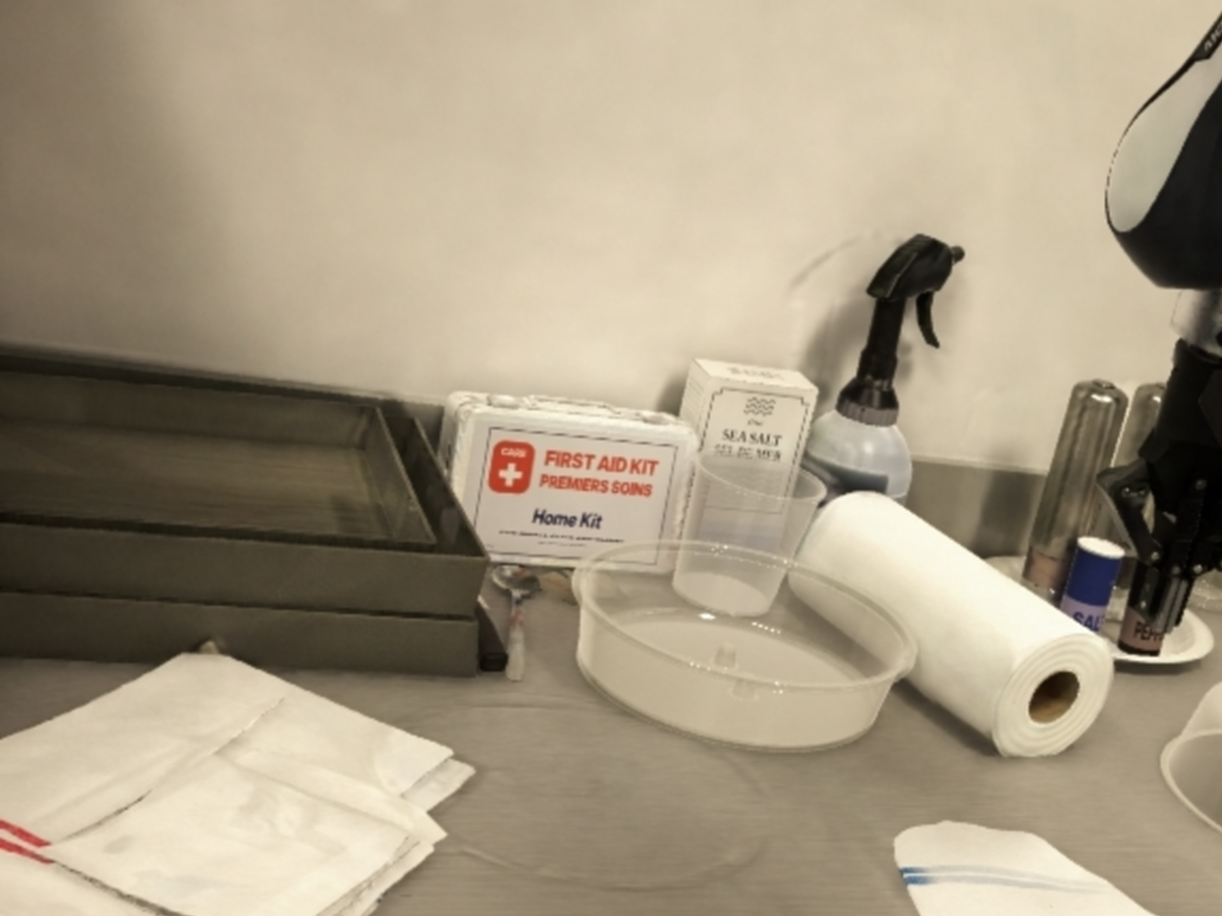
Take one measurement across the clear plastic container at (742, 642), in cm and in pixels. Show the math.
Physical span ≈ 22.5 cm
Opposite edges: (580, 612), (894, 682)
Span in the image = √((894 - 580)² + (682 - 612)²) = 322 px
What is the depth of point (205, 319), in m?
1.52
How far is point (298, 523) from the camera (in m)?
1.39
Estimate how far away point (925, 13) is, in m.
1.63
